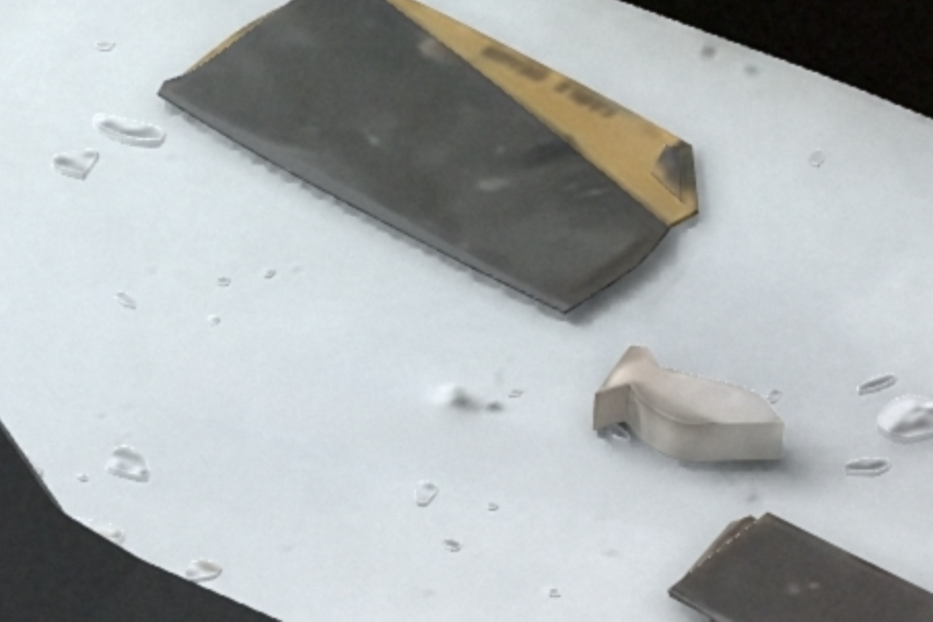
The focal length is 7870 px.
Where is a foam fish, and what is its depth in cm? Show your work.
Pixel: (684, 410)
Edges: (603, 382), (782, 445)
Span in pixels = sqrt((782 - 603)^2 + (445 - 382)^2) = 190 px
True span ≈ 4.2 cm
Distance from the camera = focal length * true span / span in pixels = 7870 * 4.2 / 190 = 174.0 cm
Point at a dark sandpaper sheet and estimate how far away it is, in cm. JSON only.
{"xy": [550, 186], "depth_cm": 184.0}
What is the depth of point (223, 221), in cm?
183.3
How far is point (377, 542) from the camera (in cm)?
173.9
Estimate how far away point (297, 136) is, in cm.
185.5
